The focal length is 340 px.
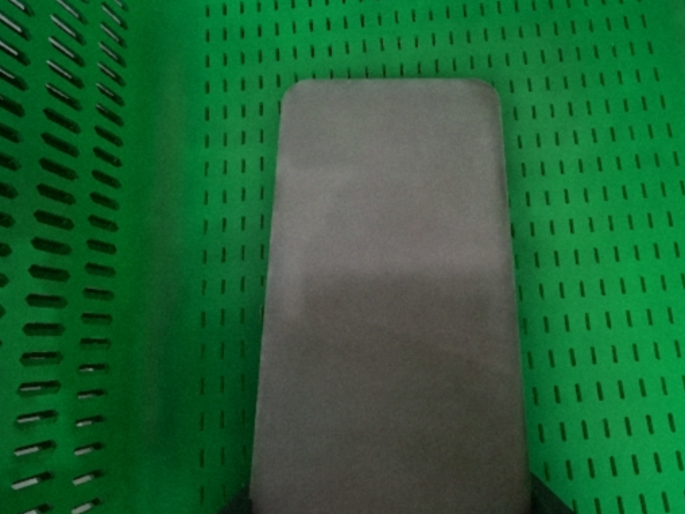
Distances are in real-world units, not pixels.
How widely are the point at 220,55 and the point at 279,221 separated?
8.6 centimetres

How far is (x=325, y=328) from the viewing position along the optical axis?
0.086 meters

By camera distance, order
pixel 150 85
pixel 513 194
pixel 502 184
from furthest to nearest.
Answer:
pixel 150 85, pixel 513 194, pixel 502 184

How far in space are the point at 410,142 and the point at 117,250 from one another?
94mm

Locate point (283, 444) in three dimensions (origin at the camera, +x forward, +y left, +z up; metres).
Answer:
(0.078, 0.013, -0.045)

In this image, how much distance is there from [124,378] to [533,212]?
0.462 feet

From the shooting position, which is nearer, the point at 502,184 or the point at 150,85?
the point at 502,184

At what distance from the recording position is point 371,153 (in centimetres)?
10.3

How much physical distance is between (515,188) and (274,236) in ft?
0.273

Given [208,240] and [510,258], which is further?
[208,240]

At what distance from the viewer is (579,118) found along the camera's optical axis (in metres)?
0.120

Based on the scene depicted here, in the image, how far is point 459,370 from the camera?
78 millimetres

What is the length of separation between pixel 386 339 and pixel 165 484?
0.085m

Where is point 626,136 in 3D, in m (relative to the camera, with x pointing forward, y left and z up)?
(0.116, -0.101, 0.042)

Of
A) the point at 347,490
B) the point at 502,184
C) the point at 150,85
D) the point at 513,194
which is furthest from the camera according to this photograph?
the point at 150,85

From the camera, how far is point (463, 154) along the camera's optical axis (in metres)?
0.099

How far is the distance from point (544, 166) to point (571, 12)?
6.4cm

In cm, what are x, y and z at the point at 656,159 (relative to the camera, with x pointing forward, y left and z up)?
(11.3, -11.1, 3.3)

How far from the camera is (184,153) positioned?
0.449 ft

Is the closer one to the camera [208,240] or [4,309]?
[4,309]

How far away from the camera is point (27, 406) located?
83 mm

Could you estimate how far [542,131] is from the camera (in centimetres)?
12.1

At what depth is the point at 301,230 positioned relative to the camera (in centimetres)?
9.7
